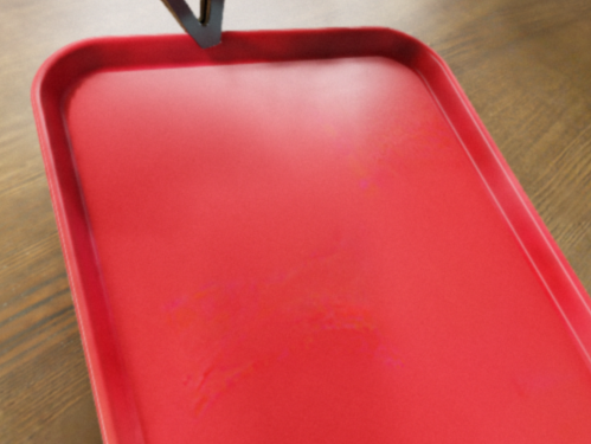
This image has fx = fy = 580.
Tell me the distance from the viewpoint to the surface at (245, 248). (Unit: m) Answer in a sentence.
The distance between the lens and the surface at (245, 248) is 0.335 m.
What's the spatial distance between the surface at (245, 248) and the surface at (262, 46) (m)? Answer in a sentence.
As the crow flies, the surface at (245, 248) to the surface at (262, 46) is 0.160 m.
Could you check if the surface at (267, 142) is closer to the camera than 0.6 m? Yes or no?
yes
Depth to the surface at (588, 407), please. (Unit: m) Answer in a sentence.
From the viewpoint of this photo, the surface at (588, 407) is 0.348 m away.
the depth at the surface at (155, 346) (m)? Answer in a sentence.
The surface at (155, 346) sits 0.291 m from the camera.
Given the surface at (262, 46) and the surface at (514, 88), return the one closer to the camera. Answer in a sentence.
Looking at the surface at (262, 46) and the surface at (514, 88), what sits nearer the lens is the surface at (262, 46).
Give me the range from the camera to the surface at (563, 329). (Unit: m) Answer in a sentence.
From the viewpoint of this photo, the surface at (563, 329) is 0.372 m away.
